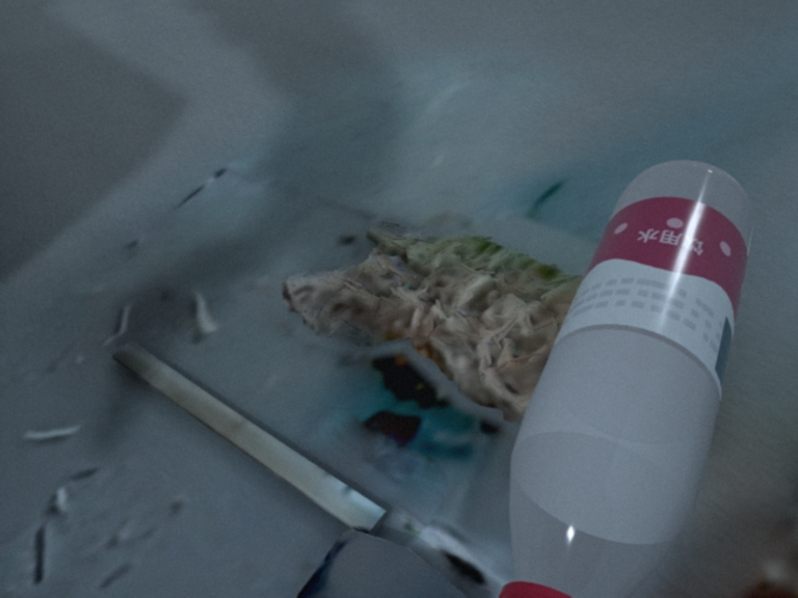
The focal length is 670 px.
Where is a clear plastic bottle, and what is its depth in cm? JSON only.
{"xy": [597, 425], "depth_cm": 21.1}
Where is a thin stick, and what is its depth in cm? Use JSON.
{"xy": [339, 503], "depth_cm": 26.4}
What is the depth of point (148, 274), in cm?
39.6
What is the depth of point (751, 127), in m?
0.45
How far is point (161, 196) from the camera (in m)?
0.46
